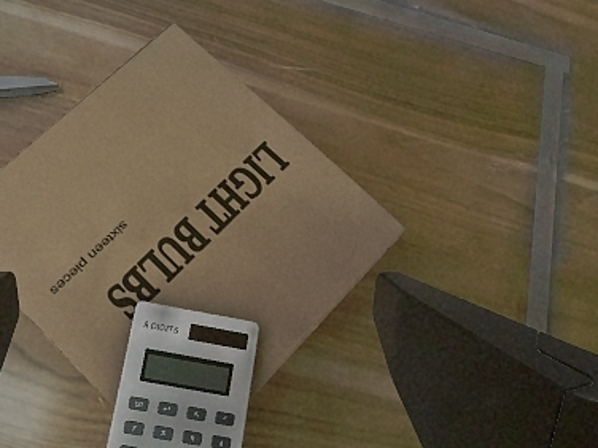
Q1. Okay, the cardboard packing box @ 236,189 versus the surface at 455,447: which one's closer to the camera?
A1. surface at 455,447

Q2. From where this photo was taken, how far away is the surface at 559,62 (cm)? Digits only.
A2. 44.6

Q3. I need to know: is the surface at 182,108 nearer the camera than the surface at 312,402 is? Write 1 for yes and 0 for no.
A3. 1

